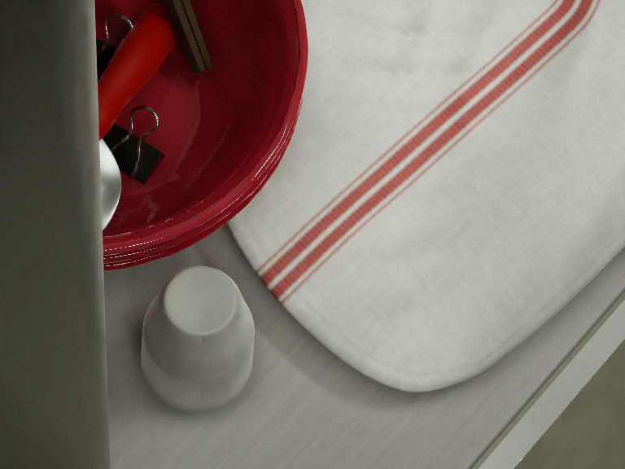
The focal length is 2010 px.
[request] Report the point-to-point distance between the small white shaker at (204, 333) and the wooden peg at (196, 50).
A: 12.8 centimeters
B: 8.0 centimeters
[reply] A
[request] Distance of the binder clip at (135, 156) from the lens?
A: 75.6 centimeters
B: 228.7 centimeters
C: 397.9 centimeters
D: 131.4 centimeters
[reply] A
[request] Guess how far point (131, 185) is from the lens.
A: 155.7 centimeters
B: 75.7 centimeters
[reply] B
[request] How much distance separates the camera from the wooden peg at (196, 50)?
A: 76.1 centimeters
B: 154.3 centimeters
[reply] A
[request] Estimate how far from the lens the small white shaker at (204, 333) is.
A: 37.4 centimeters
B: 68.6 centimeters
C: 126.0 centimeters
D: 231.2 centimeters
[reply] B
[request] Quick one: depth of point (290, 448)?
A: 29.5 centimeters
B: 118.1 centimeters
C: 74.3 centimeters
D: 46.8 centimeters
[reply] C
